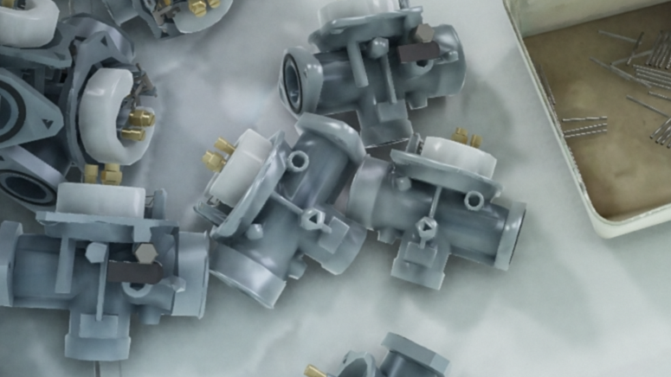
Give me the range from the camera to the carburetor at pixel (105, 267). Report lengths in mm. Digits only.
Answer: 377
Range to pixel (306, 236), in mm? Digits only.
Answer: 402
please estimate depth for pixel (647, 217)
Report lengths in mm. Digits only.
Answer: 393
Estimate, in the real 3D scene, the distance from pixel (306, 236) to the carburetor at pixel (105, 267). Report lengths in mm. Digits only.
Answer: 83
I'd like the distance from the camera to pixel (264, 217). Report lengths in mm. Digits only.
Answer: 397
